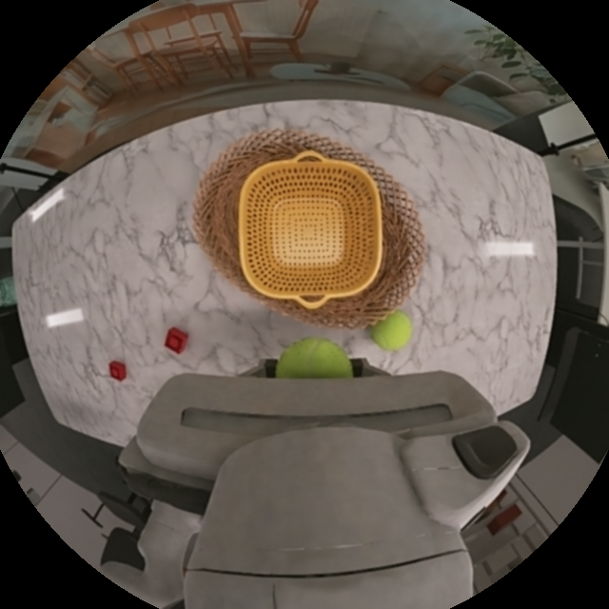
the yellow plastic basket at [248, 182] camera depth: 23.2 cm.
estimated depth of the red block at [176, 342]: 32.9 cm.
viewer distance to the spot at [526, 232]: 32.9 cm.
